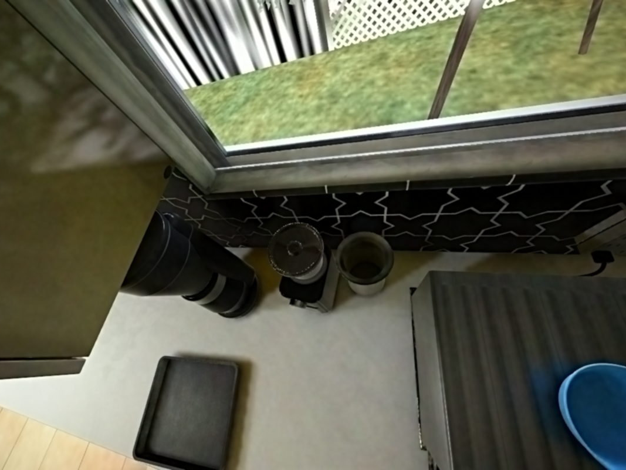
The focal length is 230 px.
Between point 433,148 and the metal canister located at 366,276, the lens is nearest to point 433,148.
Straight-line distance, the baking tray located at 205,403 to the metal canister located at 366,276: 59 cm.
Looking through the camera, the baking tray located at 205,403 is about 64 cm away.
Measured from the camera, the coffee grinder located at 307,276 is 51 cm away.
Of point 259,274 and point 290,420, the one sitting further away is point 259,274.
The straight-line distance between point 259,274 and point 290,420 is 41 cm.
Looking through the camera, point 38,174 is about 25 cm away.
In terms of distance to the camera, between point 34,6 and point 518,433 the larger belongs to point 518,433.
